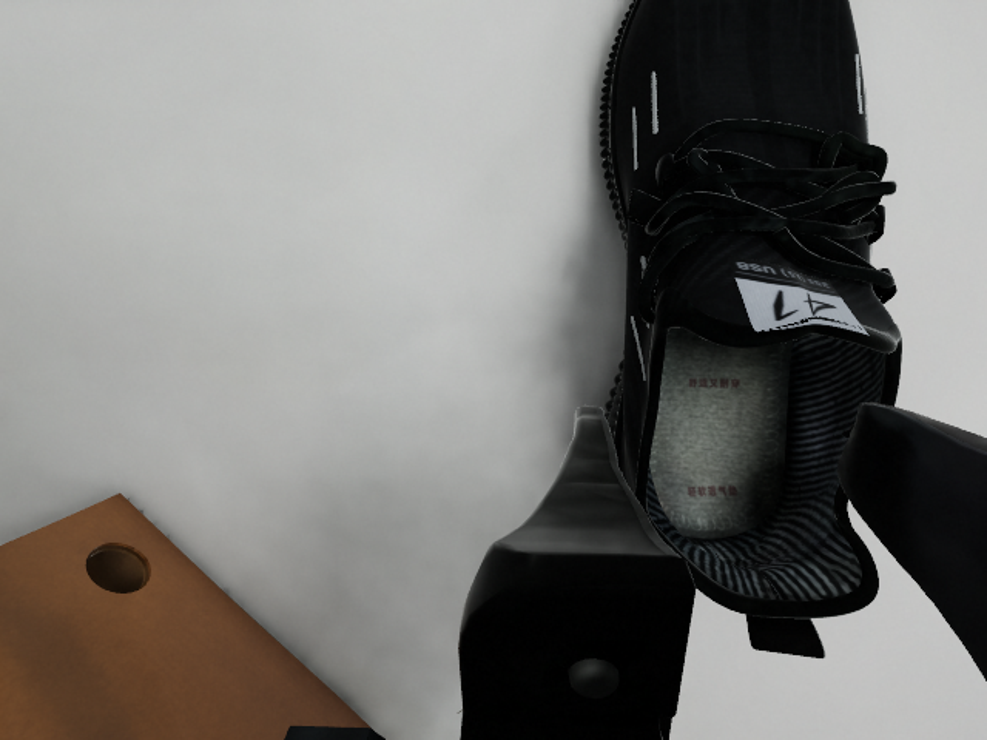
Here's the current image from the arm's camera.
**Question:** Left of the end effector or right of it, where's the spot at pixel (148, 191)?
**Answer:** Going by the photo, left.

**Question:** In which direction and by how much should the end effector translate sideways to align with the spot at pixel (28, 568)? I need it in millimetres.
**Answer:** 244 millimetres left or so.

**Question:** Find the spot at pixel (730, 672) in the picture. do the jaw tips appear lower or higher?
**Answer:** The jaw tips are higher in the picture.

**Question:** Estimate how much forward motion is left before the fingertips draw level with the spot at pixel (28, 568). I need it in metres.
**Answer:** 0.038 metres.

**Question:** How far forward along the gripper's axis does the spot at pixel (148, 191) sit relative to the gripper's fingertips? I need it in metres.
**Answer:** 0.144 metres more.

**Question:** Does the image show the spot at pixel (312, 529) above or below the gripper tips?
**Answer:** The spot at pixel (312, 529) appears below the gripper tips in the image.

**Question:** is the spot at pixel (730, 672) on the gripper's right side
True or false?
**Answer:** True

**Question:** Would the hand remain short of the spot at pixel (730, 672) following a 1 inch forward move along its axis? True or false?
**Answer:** True

